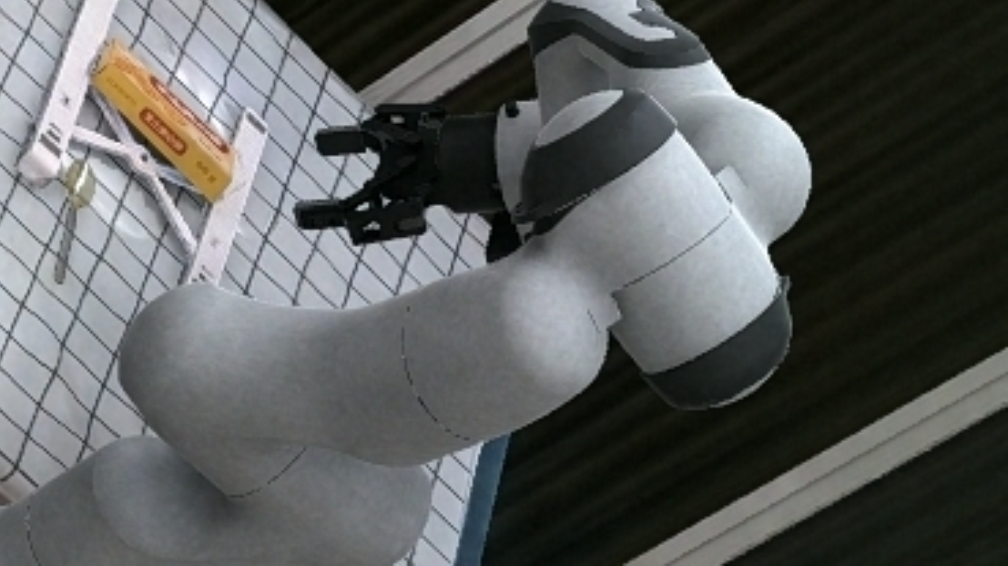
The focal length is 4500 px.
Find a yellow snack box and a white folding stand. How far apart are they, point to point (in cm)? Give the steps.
Yellow snack box: at (118, 77), depth ≈ 372.9 cm
White folding stand: at (228, 206), depth ≈ 379.6 cm
Offset across the image ≈ 14.1 cm
Depth offset = 379.6 - 372.9 = 6.7 cm
Distance = √(offset across the image² + depth offset²) = √(14.1² + 6.7²) = 15.6 cm
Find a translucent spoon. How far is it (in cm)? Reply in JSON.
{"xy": [80, 168], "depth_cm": 367.8}
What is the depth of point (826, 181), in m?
4.021
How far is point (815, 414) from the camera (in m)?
4.026
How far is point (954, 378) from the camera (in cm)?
393.6
